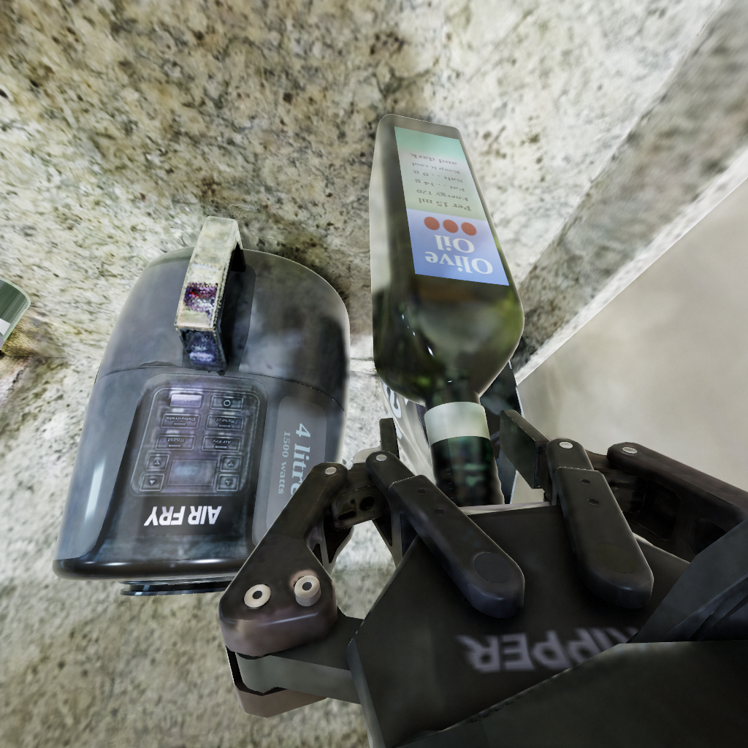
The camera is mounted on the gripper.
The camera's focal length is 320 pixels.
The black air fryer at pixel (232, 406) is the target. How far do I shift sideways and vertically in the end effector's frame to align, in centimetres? left by 15.8 cm and down by 2.7 cm
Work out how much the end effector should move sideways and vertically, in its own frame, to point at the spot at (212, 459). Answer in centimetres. left by 16.5 cm and down by 6.1 cm
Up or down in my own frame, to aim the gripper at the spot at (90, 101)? up
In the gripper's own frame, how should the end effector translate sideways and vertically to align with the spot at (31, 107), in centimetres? left by 31.1 cm and up by 21.0 cm
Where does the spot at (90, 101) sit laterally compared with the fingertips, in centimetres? left by 26.2 cm
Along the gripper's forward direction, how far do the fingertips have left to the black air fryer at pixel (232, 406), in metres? roughly 0.102 m
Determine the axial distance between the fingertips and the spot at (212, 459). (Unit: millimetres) roughly 73 mm
